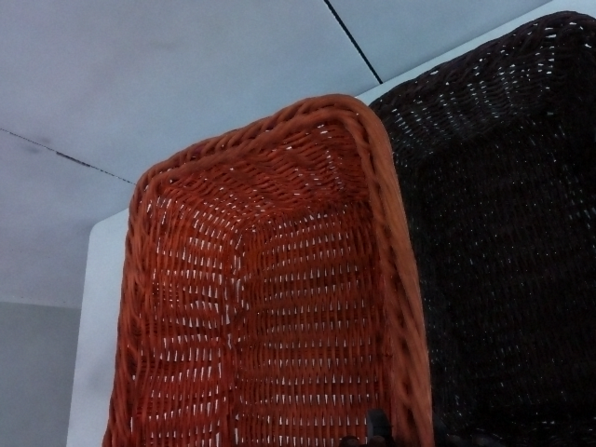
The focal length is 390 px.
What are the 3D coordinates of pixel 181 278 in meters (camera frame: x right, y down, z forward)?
(-0.090, 0.043, 0.303)

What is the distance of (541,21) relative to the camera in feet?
0.919

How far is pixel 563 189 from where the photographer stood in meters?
0.320

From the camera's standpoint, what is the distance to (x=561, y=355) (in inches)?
11.44

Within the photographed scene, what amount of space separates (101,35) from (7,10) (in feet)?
0.240

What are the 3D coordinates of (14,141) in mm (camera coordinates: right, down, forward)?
(-365, -106, 508)

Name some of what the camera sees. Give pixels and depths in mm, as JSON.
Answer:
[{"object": "orange basket", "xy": [388, 239], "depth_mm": 181}]

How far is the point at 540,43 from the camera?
0.290 metres

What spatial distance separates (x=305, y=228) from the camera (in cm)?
29.5

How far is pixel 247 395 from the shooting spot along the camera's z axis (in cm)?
28.8

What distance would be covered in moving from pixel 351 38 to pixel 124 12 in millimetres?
218

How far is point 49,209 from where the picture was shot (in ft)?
2.225

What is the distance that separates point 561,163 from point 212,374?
0.325 metres

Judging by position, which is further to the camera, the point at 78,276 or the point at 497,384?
the point at 78,276

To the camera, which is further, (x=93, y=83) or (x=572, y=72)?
(x=93, y=83)

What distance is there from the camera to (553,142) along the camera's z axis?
0.333m

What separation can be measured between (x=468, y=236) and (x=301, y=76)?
0.250m
